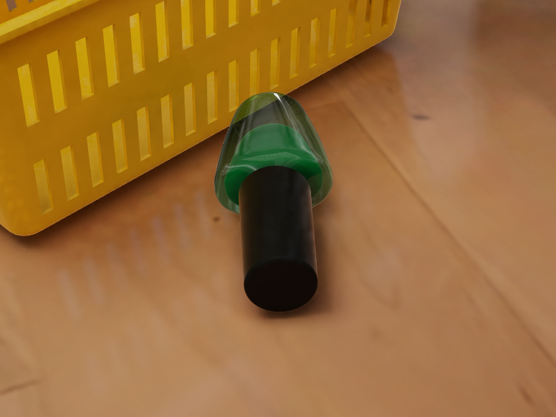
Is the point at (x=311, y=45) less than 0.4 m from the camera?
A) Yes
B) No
A
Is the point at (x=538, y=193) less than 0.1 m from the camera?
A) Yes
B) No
B
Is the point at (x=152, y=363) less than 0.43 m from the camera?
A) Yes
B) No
A
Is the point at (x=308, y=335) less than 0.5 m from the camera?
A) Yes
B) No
A
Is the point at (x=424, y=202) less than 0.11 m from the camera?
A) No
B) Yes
A
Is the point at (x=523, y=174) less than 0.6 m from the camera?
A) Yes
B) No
A
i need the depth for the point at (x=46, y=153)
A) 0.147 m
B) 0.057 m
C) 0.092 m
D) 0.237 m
D
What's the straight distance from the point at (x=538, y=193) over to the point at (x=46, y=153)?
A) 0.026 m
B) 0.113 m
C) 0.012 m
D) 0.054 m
B
